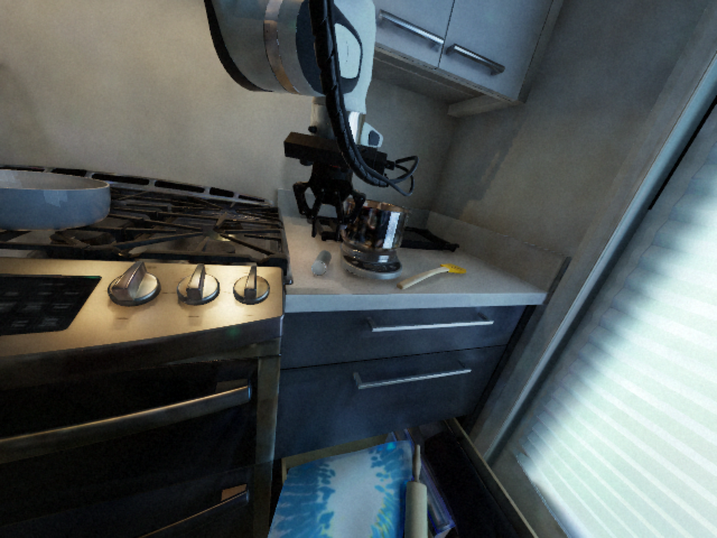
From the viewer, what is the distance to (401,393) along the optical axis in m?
0.680

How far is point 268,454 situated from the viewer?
0.512 m

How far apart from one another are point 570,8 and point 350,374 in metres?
1.143

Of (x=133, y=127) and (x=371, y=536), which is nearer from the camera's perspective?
(x=371, y=536)

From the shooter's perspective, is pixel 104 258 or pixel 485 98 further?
pixel 485 98

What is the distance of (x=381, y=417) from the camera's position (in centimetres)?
69.7

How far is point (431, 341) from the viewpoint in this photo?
0.629 meters

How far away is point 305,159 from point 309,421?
608 millimetres

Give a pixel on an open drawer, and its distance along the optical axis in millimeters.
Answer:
(491,481), 743 millimeters

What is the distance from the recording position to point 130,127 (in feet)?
2.410

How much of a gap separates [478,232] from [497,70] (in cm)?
47.6

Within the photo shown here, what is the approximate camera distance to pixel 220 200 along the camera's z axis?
0.802 m

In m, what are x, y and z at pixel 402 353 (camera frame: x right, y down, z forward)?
(0.114, 0.217, 0.612)

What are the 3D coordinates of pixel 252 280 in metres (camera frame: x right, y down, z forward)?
(-0.150, 0.017, 0.339)

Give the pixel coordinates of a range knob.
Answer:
(196, 294)

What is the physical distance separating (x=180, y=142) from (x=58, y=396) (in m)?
0.769

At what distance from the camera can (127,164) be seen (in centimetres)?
76.7

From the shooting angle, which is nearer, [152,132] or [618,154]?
[618,154]

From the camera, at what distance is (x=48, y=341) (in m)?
0.253
